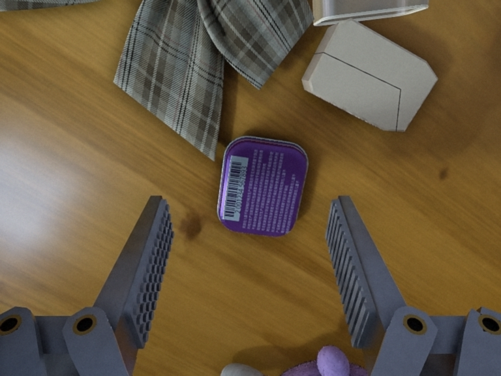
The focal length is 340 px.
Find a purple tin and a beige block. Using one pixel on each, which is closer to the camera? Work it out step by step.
Purple tin: at (256, 165), depth ≈ 18.4 cm
Beige block: at (349, 56), depth ≈ 15.7 cm
Depths: 15.7 < 18.4
Closer to the camera: beige block
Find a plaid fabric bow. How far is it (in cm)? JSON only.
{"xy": [180, 34], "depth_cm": 16.5}
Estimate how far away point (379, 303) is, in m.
0.10
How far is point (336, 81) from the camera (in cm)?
16.1
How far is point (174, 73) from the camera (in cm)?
17.3
